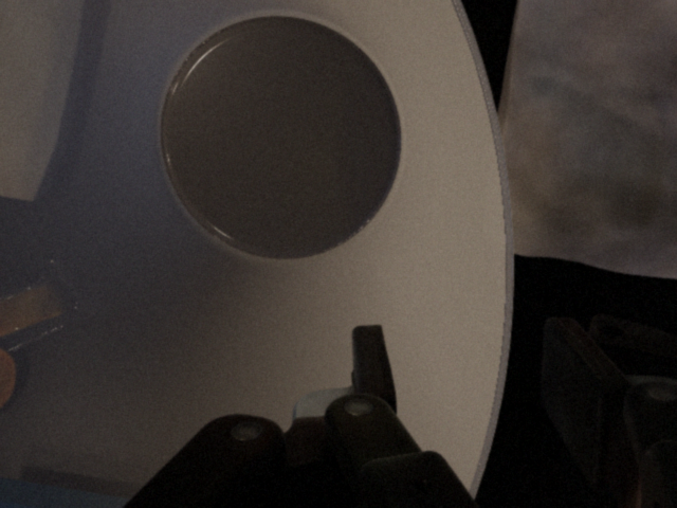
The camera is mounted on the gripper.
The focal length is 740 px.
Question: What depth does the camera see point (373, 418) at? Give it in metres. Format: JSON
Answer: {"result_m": 0.120}

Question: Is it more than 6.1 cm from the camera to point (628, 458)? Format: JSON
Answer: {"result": true}

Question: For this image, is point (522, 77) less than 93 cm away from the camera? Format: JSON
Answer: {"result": true}

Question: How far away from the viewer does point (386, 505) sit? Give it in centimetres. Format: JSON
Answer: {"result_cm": 9.2}

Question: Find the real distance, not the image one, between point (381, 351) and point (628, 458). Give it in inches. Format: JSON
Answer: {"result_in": 2.0}

